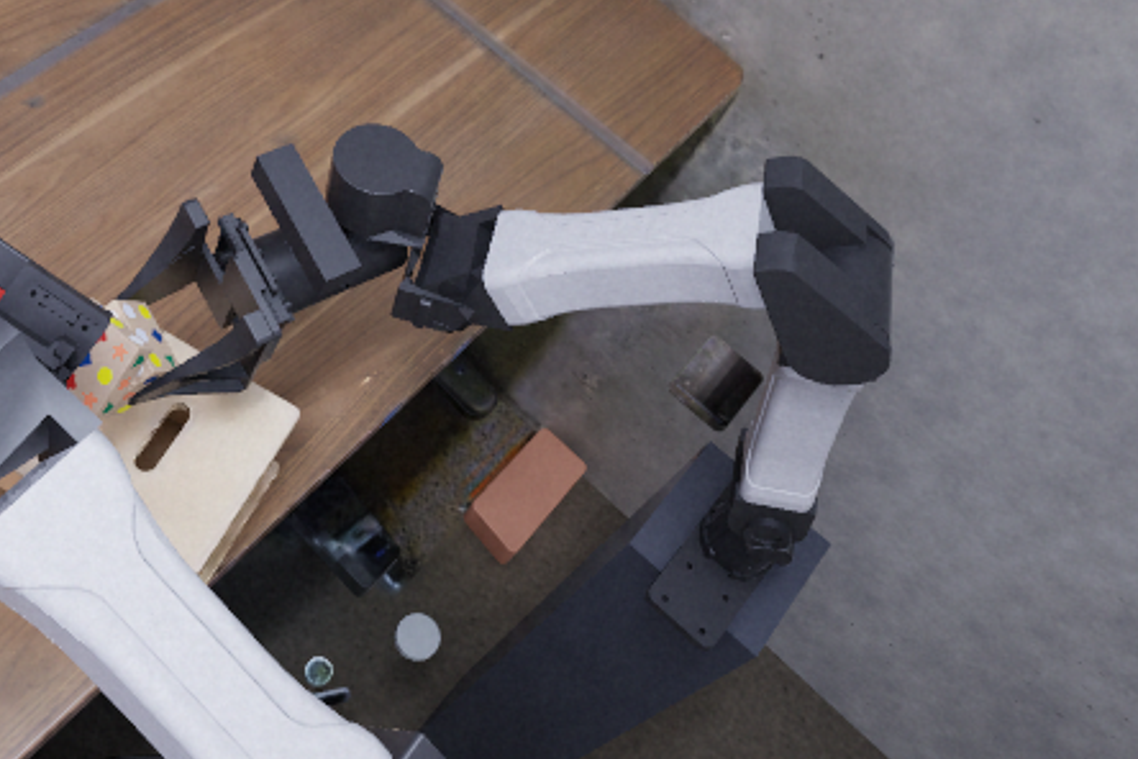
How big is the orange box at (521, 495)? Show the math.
Physical size: about 21.7 cm
Edge pixels: (482, 542), (566, 444)
Apparent size = sqrt((566 - 482)^2 + (542 - 444)^2) = 129 px
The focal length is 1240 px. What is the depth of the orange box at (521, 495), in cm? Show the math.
Distance = focal length * physical size / apparent size = 1240 * 21.7 / 129 = 208.6 cm
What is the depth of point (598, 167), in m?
1.280
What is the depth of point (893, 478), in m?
1.616
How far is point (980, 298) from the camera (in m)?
1.375
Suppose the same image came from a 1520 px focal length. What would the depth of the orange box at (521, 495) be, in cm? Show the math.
Distance = focal length * physical size / apparent size = 1520 * 21.7 / 129 = 255.7 cm
